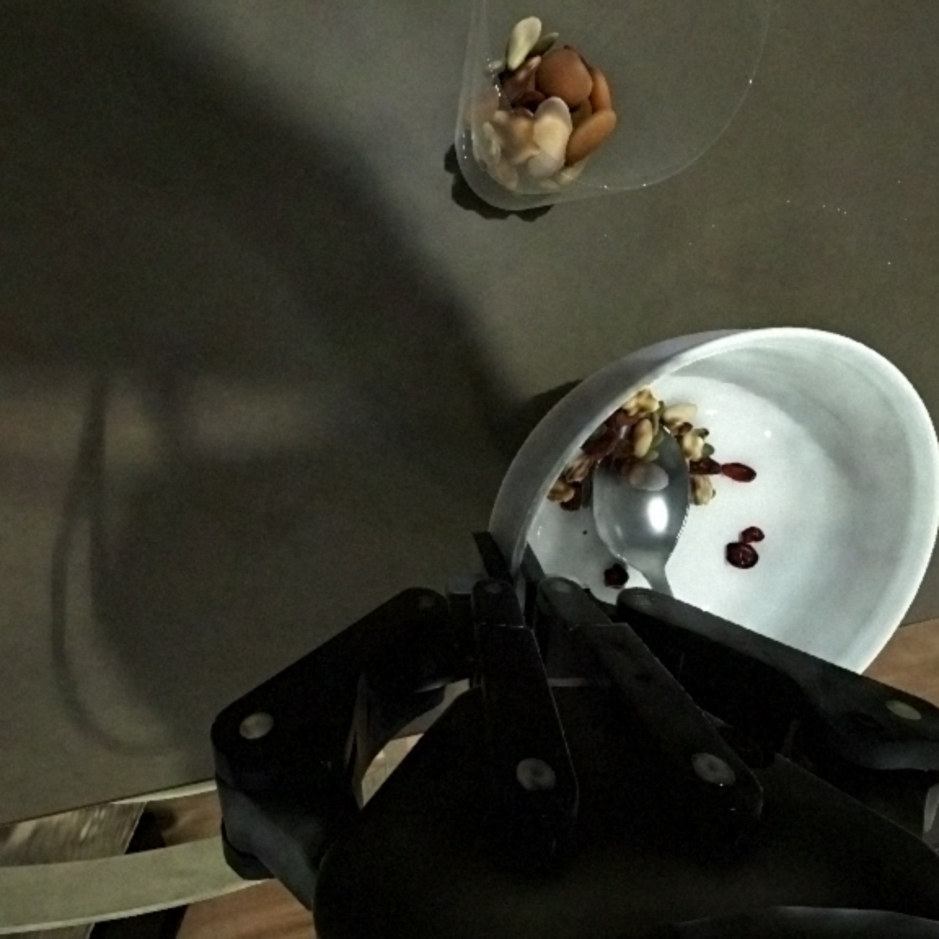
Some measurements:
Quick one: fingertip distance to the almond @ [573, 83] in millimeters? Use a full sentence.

The distance from the fingertips to the almond @ [573, 83] is 165 mm.

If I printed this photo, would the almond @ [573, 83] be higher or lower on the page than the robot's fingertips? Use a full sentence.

In the photo, the almond @ [573, 83] appears higher than the robot's fingertips.

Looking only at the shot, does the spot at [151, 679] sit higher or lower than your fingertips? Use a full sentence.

In the shot, the spot at [151, 679] appears lower than the fingertips.

